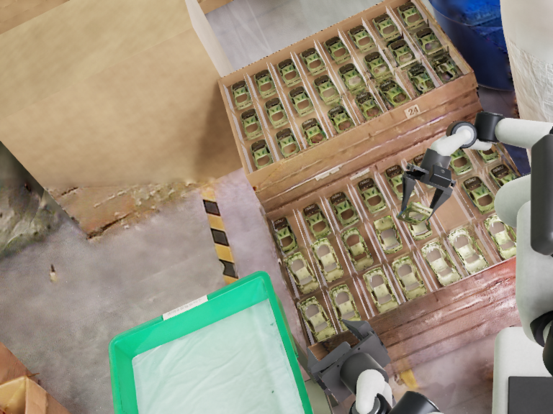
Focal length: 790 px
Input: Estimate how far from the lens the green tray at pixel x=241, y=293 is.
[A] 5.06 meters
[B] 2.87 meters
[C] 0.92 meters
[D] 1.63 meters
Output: [D]
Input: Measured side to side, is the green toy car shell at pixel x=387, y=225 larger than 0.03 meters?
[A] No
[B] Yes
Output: [B]
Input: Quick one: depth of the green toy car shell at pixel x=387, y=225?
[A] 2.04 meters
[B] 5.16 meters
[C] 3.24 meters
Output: [A]
